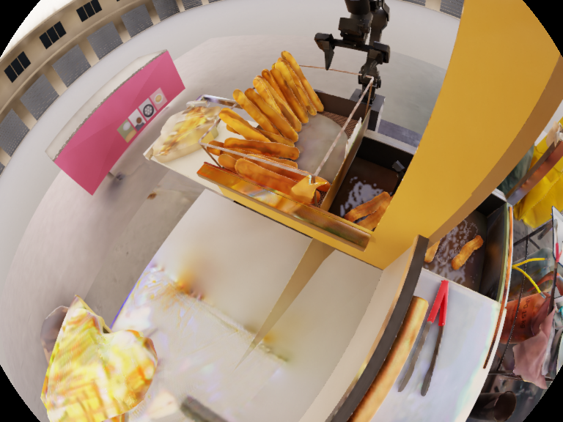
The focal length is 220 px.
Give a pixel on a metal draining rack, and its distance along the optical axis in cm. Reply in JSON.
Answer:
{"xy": [344, 108], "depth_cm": 74.9}

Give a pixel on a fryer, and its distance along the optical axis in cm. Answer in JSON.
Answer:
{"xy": [491, 270], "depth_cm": 50.3}

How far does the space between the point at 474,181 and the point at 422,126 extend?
94.07 inches

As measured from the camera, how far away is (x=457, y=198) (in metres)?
0.213

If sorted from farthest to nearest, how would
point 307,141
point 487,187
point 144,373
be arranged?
point 307,141, point 144,373, point 487,187

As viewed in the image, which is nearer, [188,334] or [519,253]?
[188,334]

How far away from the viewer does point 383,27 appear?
1.775ft

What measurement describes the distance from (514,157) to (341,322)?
0.483 m

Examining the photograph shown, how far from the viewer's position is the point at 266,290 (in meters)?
0.543

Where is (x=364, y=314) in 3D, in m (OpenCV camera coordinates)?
(0.201, 0.250, 0.467)

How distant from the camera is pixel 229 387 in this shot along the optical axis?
423 mm

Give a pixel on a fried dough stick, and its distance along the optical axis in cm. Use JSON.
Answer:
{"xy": [251, 110], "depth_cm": 61.0}

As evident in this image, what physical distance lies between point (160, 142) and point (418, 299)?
102.6cm

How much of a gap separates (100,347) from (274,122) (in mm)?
880

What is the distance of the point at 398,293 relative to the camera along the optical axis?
28.3cm

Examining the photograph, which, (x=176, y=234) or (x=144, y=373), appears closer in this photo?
(x=144, y=373)

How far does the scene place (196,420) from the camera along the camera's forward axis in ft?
1.225

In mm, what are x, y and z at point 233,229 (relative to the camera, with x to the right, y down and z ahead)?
(-143, 56, 644)

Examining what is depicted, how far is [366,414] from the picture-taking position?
0.667ft

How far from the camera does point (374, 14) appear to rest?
510 mm
